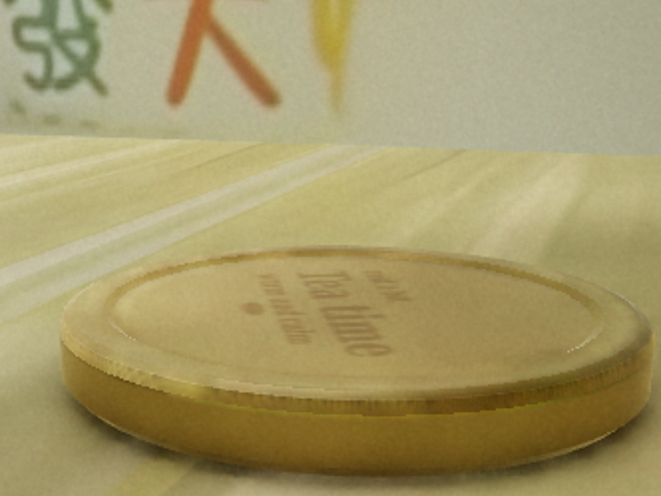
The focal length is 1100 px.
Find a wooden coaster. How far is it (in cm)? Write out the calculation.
Position in the image: (409, 351)
Endpoints: (60, 349), (652, 373)
Apparent size = √((652 − 60)² + (373 − 349)²) = 592 px
True size ≈ 6.8 cm
Distance = focal length × true size ÷ apparent size = 1100 × 6.8 ÷ 592 = 12.6 cm
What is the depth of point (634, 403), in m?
0.125
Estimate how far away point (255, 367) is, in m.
0.123
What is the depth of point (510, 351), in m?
0.126
